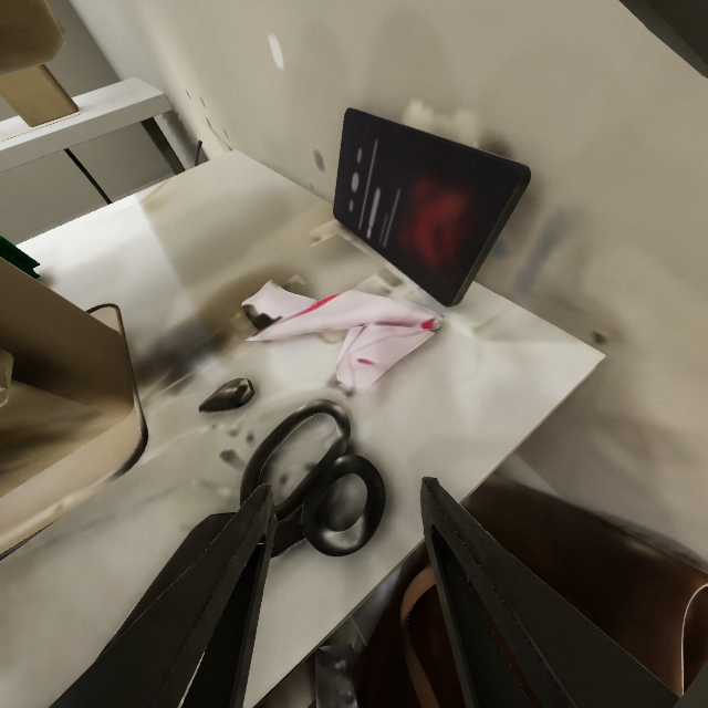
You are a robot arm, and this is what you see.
Q: how much do we translate the arm in the plane at right angles to the fingers to target the pink cloth scrap at (384, 345)
[millimetres]
A: Right by 26 mm and up by 23 mm
Q: How far apart sideways are the gripper tips and the phone at (413, 177), and in what direction? [millimetres]
A: Right by 48 mm
Q: How far is point (505, 199) from where the fingertips are? [millimetres]
A: 152 mm
Q: How far does point (581, 531) sit from the gripper fingertips? [millimetres]
A: 279 mm
Q: lateral delta fingertips to point (11, 20)
[millimetres]
A: Left by 102 mm
